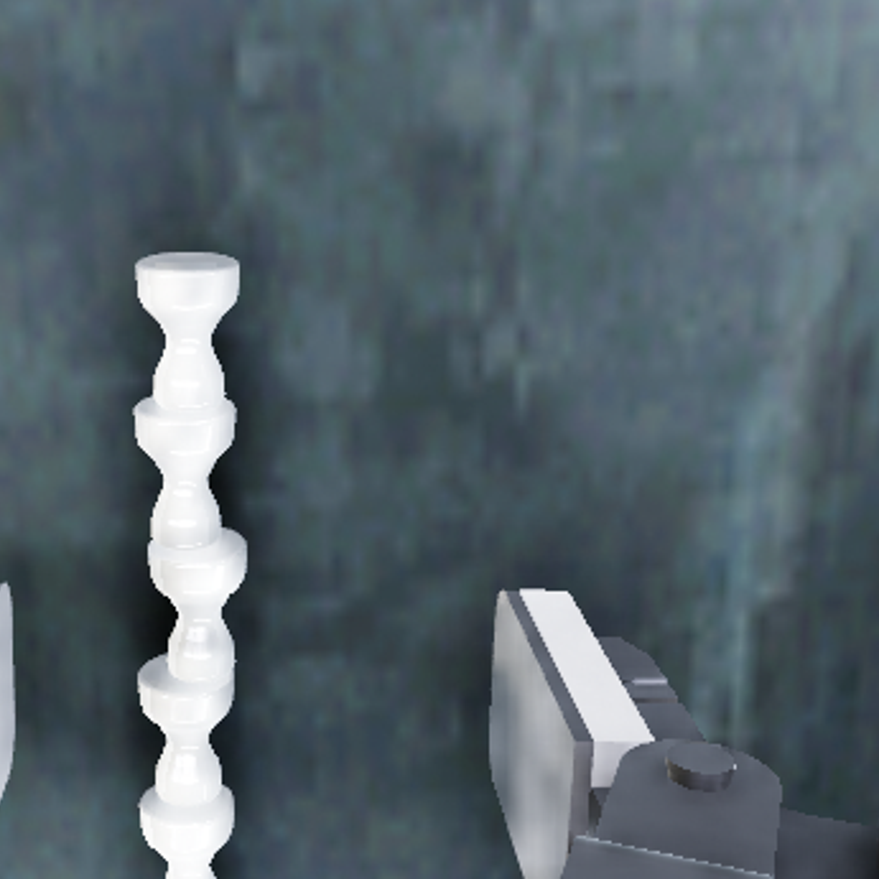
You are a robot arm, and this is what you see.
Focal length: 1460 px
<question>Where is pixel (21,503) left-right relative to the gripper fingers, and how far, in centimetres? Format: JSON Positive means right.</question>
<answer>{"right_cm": -3}</answer>
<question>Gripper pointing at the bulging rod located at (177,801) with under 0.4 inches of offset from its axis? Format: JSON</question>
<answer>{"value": false}</answer>
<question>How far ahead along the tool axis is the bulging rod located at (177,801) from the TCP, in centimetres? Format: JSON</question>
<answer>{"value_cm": 1}</answer>
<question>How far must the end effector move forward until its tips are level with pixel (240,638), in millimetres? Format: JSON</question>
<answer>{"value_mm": 18}</answer>
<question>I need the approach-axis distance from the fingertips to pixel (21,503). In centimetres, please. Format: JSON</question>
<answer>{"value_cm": 2}</answer>
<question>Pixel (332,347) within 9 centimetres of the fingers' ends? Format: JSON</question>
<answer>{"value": true}</answer>
